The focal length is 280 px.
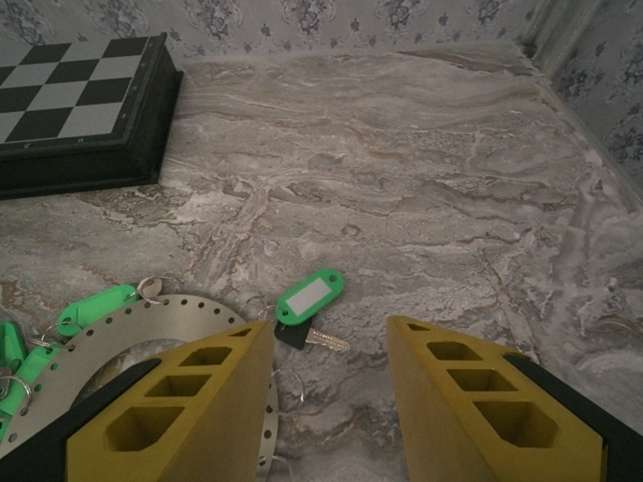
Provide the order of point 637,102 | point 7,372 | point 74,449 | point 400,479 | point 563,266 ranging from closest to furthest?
point 74,449, point 400,479, point 7,372, point 563,266, point 637,102

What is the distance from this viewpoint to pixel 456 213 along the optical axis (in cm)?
21.9

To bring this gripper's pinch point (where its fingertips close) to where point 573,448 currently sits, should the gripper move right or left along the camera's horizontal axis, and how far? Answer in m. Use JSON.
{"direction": "right", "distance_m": 0.033}

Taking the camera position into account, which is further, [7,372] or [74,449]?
[7,372]

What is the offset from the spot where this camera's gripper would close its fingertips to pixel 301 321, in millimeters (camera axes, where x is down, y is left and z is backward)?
(18, 15, -72)

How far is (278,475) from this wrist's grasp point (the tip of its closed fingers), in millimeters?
99

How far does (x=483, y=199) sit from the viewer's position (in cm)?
22.6

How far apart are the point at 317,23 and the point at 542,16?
0.295m

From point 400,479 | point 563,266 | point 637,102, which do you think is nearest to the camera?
point 400,479

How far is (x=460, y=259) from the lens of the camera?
0.198 metres

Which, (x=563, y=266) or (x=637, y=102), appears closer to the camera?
(x=563, y=266)

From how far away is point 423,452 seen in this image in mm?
63

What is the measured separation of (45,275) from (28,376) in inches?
2.88

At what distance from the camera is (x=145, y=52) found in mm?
278

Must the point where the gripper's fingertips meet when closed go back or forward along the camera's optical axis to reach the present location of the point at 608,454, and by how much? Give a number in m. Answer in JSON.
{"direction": "back", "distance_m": 0.060}

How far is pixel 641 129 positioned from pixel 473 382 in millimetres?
403

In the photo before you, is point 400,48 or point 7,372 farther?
point 400,48

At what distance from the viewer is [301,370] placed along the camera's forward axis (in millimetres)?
163

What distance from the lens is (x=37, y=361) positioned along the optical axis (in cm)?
16.1

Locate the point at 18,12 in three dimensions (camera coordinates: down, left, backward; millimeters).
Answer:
(-268, 355, -325)

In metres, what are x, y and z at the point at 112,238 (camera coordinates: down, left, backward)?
(-0.002, 0.161, -0.214)

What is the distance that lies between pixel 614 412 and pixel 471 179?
0.565ft

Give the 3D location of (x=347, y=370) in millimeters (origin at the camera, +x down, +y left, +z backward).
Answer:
(76, -15, -163)

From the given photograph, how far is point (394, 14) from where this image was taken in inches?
13.87

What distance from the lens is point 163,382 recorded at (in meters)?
0.060

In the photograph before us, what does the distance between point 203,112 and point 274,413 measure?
0.945 feet

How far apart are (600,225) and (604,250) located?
0.077 feet
